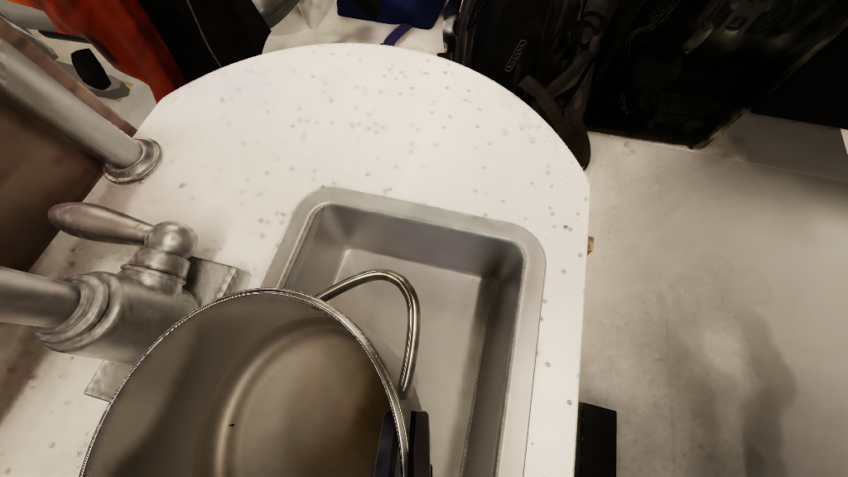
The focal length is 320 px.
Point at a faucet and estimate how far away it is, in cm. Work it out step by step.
Position in the image: (35, 296)
Edge pixels: (35, 326), (41, 275)
Apparent size = sqrt((41 - 35)^2 + (326 - 275)^2) = 51 px
Actual size: about 2.1 cm
Depth = focal length * actual size / apparent size = 320 * 2.1 / 51 = 13.2 cm
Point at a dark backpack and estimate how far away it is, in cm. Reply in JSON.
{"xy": [579, 55], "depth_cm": 70.0}
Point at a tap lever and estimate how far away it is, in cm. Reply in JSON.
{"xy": [90, 219], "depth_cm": 17.6}
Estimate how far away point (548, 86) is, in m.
0.77
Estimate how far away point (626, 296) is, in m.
0.77
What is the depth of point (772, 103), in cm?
93.4
